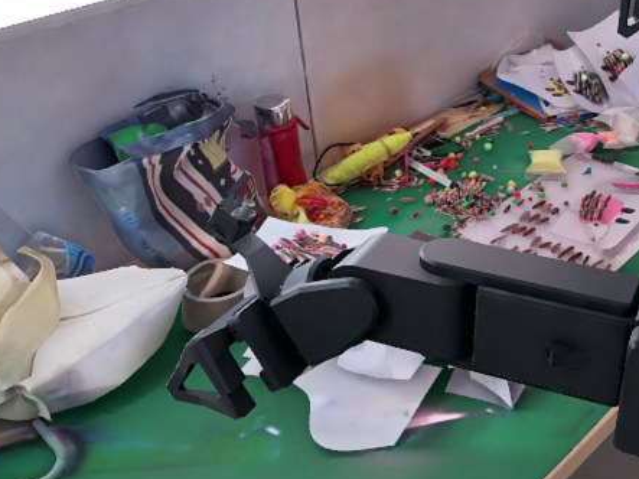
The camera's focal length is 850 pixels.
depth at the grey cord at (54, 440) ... 88.8 cm
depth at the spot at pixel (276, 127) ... 115.2 cm
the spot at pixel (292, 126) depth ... 116.8 cm
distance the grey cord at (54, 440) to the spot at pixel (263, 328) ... 35.5 cm
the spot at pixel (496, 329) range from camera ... 54.3 cm
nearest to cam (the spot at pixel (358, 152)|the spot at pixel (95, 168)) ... The spot at pixel (95, 168)
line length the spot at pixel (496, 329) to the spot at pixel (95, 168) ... 65.2 cm
